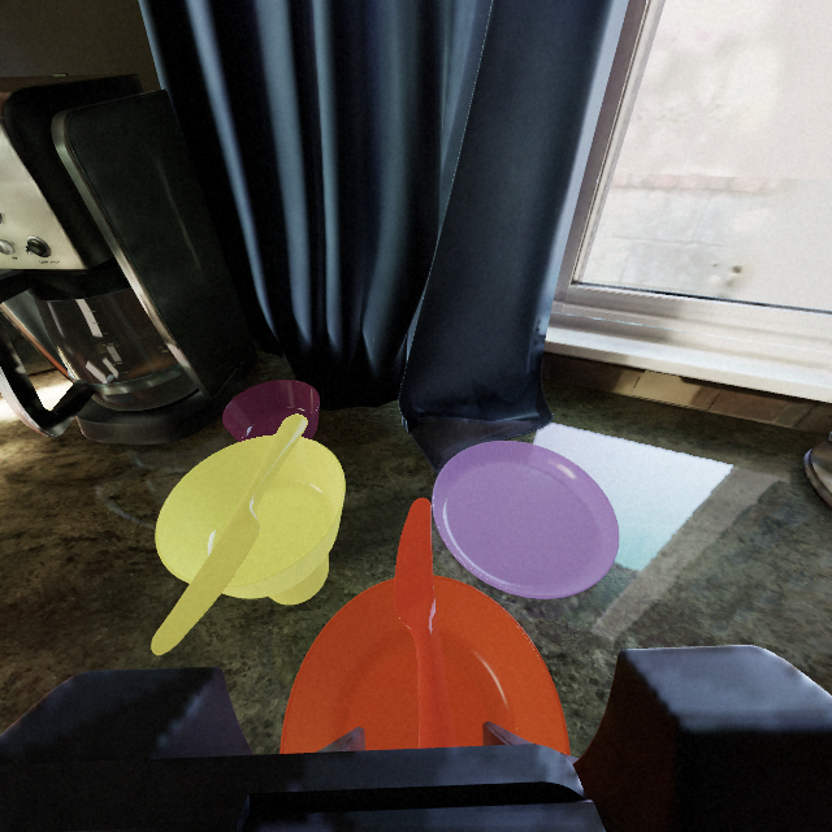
Prompt: What planar move lines the claw up with the yellow utensil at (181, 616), no forward motion?
A) right: 12 centimetres, then up: 0 centimetres
B) left: 12 centimetres, then up: 0 centimetres
Response: B

Prompt: Move the end effector until it points at the spot at (498, 265) — how far in each direction, sideways and vertical?
A) right: 9 centimetres, then up: 24 centimetres
B) left: 9 centimetres, then up: 24 centimetres
C) left: 9 centimetres, then down: 24 centimetres
D) right: 9 centimetres, then down: 24 centimetres
Response: A

Prompt: Given the gripper's current pointing direction, how far ahead of the fingertips is the yellow utensil?
A) 6 centimetres
B) 11 centimetres
Response: A

Prompt: how much to nudge the hand left or right for the purple plate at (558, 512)
A) right: 15 centimetres
B) left: 15 centimetres
Response: A

Prompt: I need the distance from the fingertips to the orange knife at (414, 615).
A) 3 centimetres
B) 5 centimetres
Response: B

Prompt: What distance along the pointing axis separates the jaws from the purple plate?
A) 53 centimetres
B) 77 centimetres
C) 36 centimetres
D) 25 centimetres
Response: D

Prompt: How far apart sideways are the gripper tips and the spot at (510, 206), and in what direction?
A) right: 9 centimetres
B) left: 9 centimetres
Response: A

Prompt: State the up/down offset of the spot at (510, 206) from the gripper's pointing line in the end effector's frame.
A) down: 29 centimetres
B) up: 29 centimetres
Response: B

